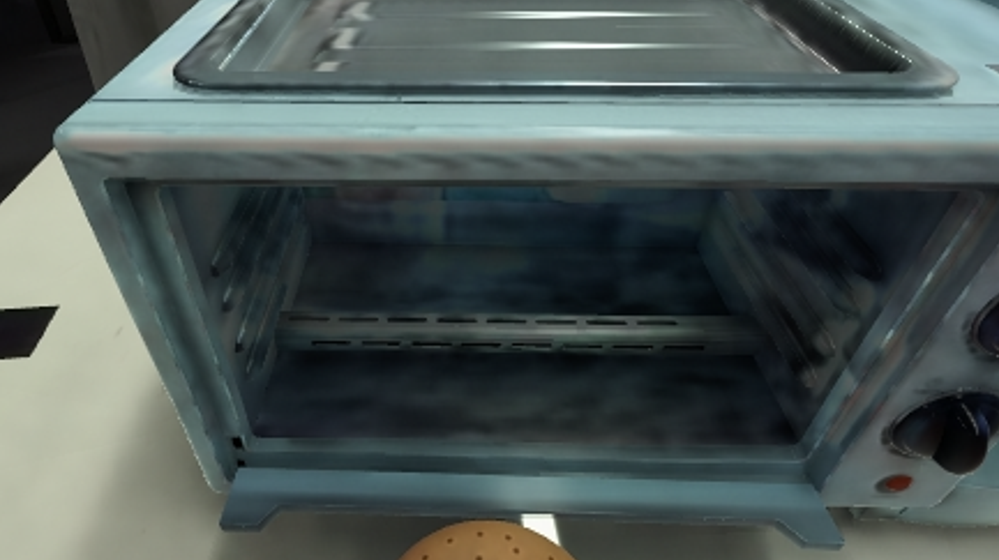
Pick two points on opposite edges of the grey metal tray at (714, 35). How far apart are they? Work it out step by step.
True span ~ 22.8 cm
Opposite edges: (215, 24), (880, 24)
Span in the image = 880 - 215 = 665 px
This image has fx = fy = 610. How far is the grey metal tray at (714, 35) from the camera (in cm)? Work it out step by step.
Distance from the camera = focal length * true span / span in the image = 610 * 22.8 / 665 = 20.9 cm
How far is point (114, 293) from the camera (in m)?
0.427
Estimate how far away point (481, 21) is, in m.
0.249
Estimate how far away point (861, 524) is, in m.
0.290
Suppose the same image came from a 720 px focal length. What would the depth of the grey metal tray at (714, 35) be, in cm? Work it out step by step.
Distance from the camera = focal length * true span / span in the image = 720 * 22.8 / 665 = 24.7 cm
